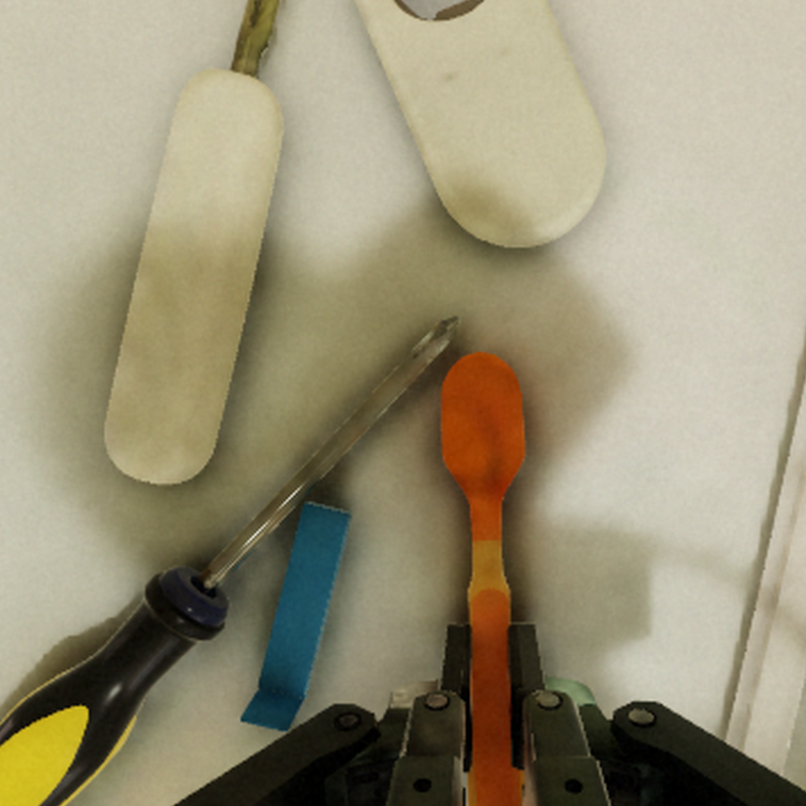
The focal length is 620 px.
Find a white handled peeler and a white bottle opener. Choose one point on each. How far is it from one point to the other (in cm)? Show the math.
White handled peeler: at (228, 112), depth ≈ 16.3 cm
White bottle opener: at (480, 112), depth ≈ 17.2 cm
Difference in the image plane ≈ 6.6 cm
Depth difference = 17.2 − 16.3 = 0.9 cm
Straight-line distance = √(difference in the image plane² + depth difference²) = √(6.6² + 0.9²) = 6.7 cm
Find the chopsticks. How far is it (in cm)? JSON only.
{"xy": [752, 723], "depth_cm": 18.1}
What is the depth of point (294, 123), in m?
0.181
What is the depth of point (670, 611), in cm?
18.6
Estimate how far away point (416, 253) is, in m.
0.183
